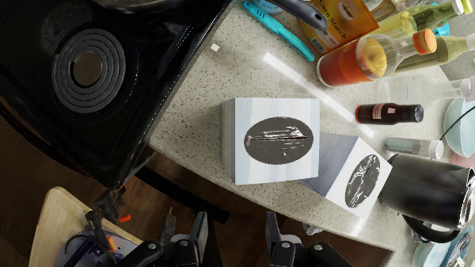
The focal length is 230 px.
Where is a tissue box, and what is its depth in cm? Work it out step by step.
Position in the image: (286, 131)
Opposite edges: (270, 98), (270, 182)
Size in pixels = 182 − 98 = 84 px
Actual size ≈ 10.9 cm
Depth = focal length × actual size / size in pixels = 230 × 10.9 / 84 = 29.8 cm
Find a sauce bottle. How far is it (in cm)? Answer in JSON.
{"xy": [354, 58], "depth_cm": 32.1}
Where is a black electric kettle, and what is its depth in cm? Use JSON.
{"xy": [439, 204], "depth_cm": 29.0}
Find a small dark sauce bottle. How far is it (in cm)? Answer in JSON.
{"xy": [378, 111], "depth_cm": 39.2}
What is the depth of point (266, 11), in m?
0.423
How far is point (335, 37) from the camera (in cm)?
37.9
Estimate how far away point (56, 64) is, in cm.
28.5
